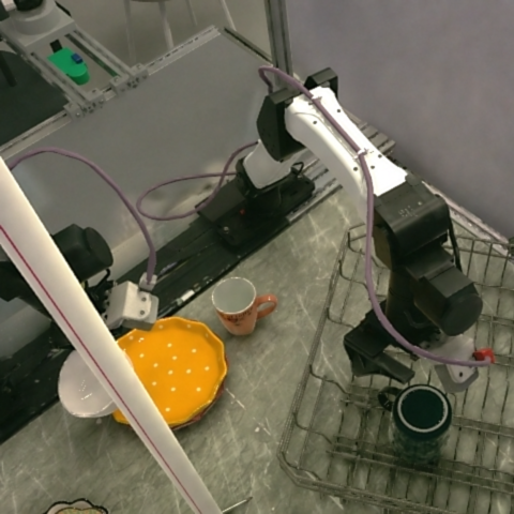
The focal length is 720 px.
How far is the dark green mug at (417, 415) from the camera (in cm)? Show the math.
Actual size ≈ 11.6 cm
Opposite edges: (409, 385), (431, 461)
Size in pixels = √((431 − 409)² + (461 − 385)²) = 79 px
Distance = focal length × actual size ÷ size in pixels = 720 × 11.6 ÷ 79 = 105.7 cm
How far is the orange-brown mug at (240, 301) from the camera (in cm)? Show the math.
Actual size ≈ 9.0 cm
Opposite edges: (221, 281), (258, 320)
Size in pixels = √((258 − 221)² + (320 − 281)²) = 54 px
Distance = focal length × actual size ÷ size in pixels = 720 × 9.0 ÷ 54 = 120.0 cm
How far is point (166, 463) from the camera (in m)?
0.676
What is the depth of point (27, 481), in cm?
105.9
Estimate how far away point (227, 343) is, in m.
1.183
